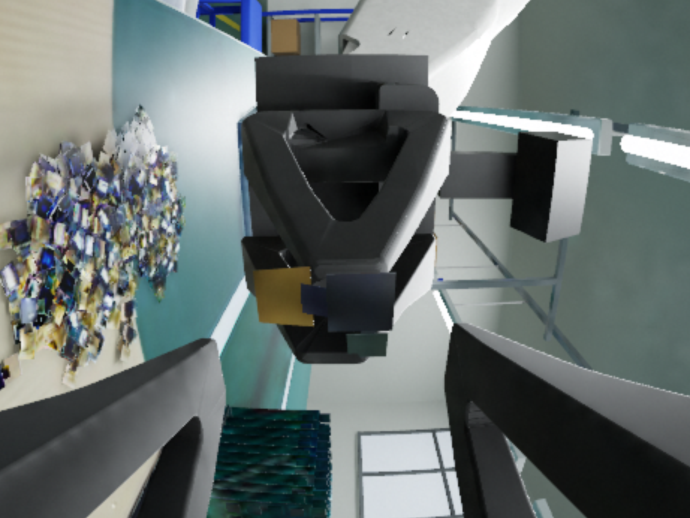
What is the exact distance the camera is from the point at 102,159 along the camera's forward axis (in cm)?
24.9

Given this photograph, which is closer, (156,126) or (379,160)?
(379,160)

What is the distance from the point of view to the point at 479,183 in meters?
0.184

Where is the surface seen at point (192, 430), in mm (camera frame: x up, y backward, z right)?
(-28, -65, -25)

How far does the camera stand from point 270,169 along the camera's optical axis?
0.360ft

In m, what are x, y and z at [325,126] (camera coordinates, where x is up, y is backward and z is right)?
(0.042, -0.135, -0.006)

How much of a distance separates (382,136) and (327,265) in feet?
0.218

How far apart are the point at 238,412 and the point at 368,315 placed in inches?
16.33

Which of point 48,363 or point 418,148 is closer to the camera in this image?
point 418,148

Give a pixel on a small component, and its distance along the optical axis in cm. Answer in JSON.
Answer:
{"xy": [48, 231], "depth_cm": 19.1}

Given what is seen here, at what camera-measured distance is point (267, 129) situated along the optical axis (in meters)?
0.125

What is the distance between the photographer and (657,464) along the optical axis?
0.022 metres

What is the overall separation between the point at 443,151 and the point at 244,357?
615mm

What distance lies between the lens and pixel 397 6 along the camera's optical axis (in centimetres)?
26.3

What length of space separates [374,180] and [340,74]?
0.049m

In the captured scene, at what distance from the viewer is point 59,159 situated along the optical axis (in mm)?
203

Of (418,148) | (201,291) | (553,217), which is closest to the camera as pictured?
(418,148)

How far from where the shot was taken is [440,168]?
12.4 cm
